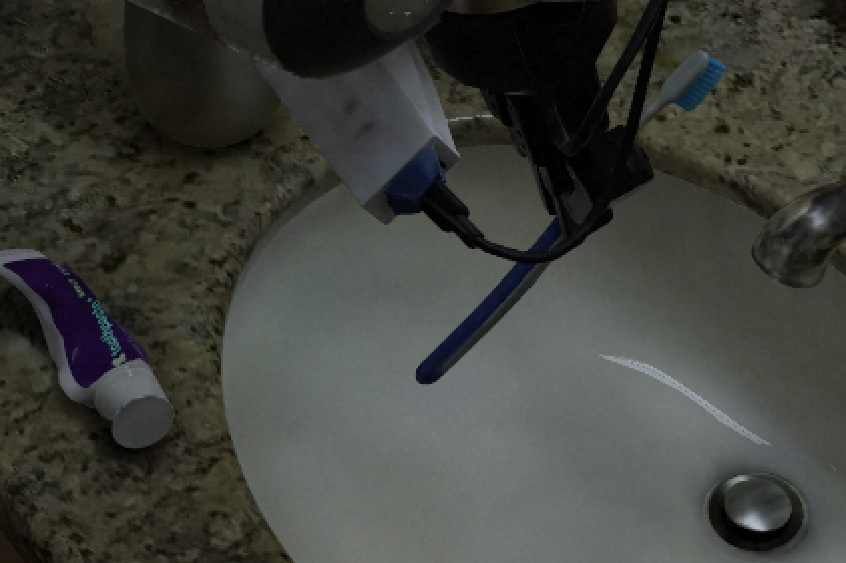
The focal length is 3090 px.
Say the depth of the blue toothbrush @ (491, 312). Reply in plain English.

Around 1.28 m.

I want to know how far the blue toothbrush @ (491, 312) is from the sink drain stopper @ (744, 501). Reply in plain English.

That's roughly 0.41 m.

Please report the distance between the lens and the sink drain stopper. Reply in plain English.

Estimated at 1.66 m.

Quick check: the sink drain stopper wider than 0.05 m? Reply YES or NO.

NO

